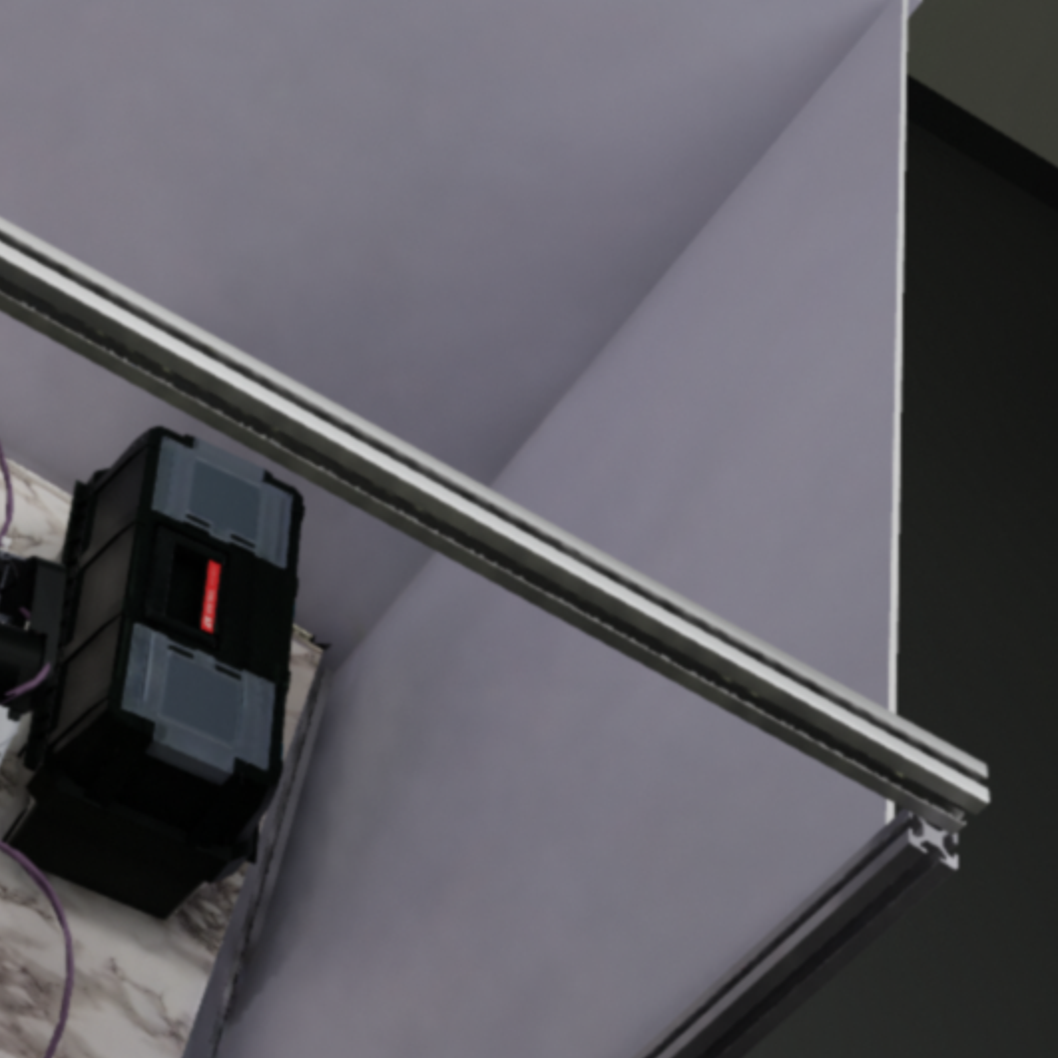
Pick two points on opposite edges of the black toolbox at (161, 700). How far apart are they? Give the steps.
Physical size ~ 44.7 cm
Edges: (122, 904), (211, 444)
Size in pixels = sqrt((211 - 122)**2 + (904 - 444)**2) = 469 px
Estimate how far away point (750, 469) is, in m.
1.946
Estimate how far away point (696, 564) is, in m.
1.940
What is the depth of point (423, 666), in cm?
250.9
